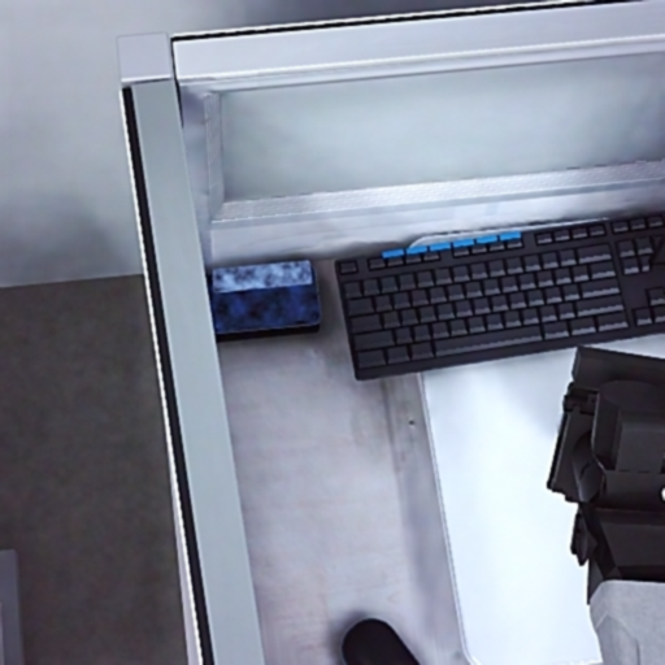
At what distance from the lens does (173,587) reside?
2228 mm

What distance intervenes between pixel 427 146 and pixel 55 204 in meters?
0.855

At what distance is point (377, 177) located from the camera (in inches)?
57.14

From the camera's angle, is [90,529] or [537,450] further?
[90,529]

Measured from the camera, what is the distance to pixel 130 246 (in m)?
2.283

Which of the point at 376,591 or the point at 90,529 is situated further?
the point at 90,529

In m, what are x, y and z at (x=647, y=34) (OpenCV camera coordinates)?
(0.257, -0.243, 1.232)

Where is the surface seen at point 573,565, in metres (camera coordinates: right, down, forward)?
(0.233, 0.226, 1.461)

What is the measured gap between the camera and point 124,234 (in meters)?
2.239

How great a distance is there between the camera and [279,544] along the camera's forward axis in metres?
1.504

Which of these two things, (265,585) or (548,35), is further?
(265,585)

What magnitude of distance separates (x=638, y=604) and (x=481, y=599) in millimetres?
383

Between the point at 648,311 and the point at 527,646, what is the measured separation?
360 millimetres

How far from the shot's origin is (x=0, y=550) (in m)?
2.231

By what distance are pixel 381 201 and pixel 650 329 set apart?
0.304 m

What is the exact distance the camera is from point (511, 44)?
1.222m

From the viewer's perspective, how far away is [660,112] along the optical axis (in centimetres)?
139.9

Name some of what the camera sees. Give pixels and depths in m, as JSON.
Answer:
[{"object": "black keyboard", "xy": [564, 285], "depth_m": 1.536}]
